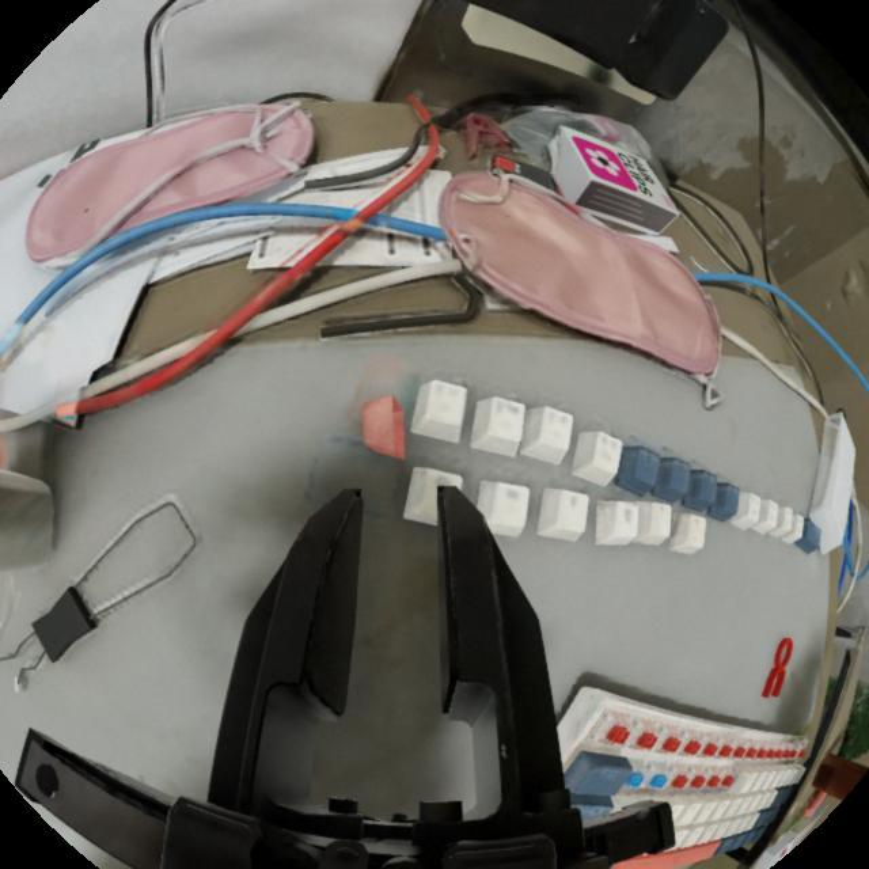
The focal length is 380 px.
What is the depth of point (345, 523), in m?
0.075
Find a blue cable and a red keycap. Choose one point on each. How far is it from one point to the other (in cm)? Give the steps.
Blue cable: pixel (270, 207), depth ≈ 12.4 cm
Red keycap: pixel (375, 416), depth ≈ 11.7 cm
Gap across the image ≈ 9.9 cm
Depth gap = 12.4 - 11.7 = 0.7 cm
Total distance = √(gap across the image² + depth gap²) = √(9.9² + 0.7²) = 9.9 cm
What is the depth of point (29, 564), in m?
0.077
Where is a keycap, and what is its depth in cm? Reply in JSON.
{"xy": [641, 471], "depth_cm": 13.9}
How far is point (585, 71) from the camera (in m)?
0.140
